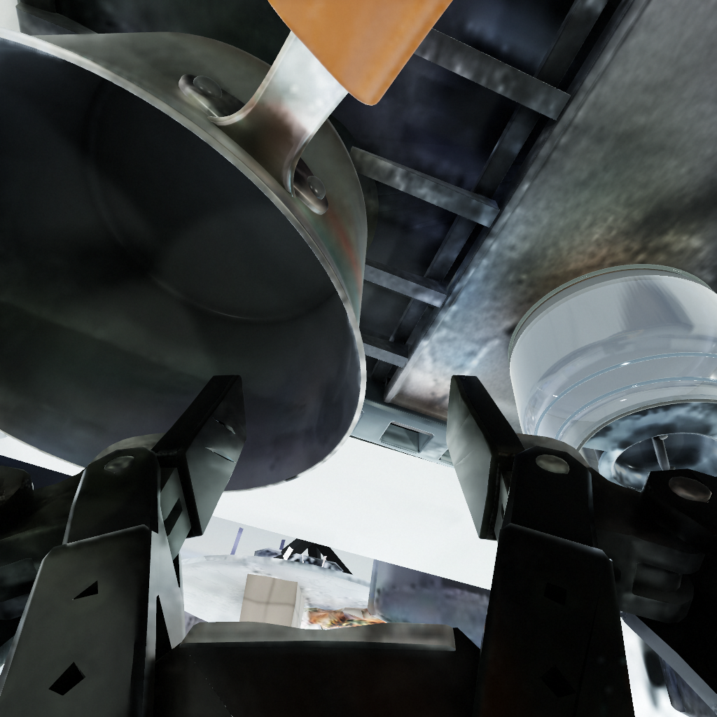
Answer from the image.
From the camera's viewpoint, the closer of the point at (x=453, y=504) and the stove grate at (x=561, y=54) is the stove grate at (x=561, y=54).
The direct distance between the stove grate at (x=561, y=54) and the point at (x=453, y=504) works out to 17.8 in.
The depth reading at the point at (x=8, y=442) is 21.6 in.
